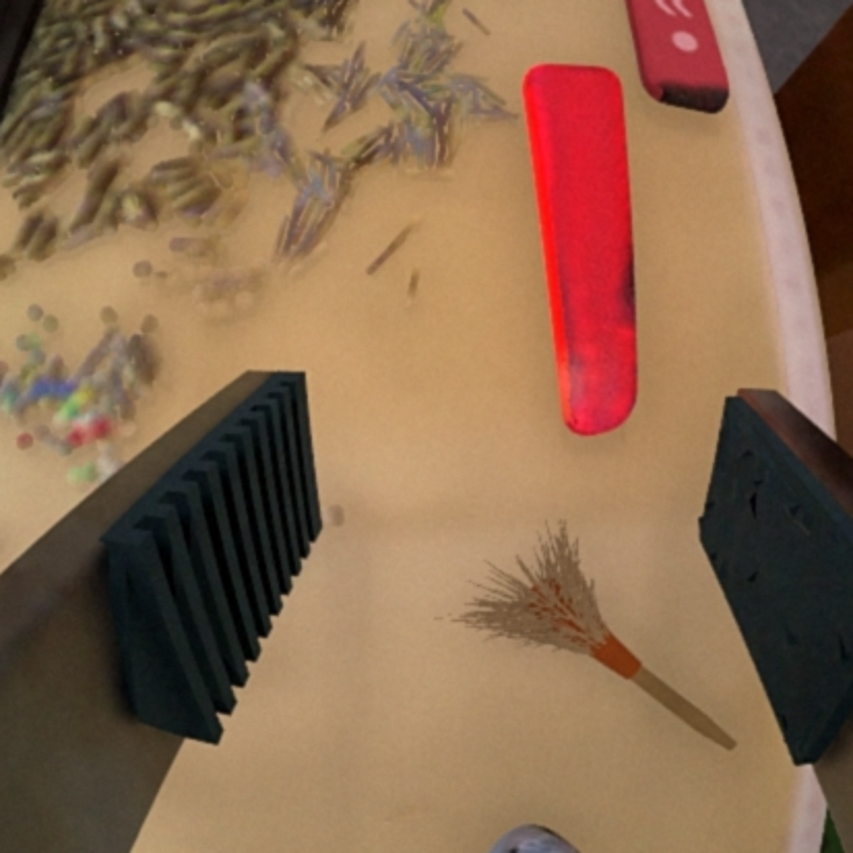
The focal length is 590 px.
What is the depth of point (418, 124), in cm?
12.2
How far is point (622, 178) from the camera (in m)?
0.113
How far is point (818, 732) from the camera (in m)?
0.041
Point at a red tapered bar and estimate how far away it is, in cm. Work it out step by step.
Location: (587, 176)
Opposite edges: (543, 252), (634, 241)
Size in pixels = √((634 - 543)² + (252 - 241)²) = 92 px
Actual size ≈ 1.8 cm
Depth = focal length · actual size / size in pixels = 590 · 1.8 / 92 = 11.5 cm
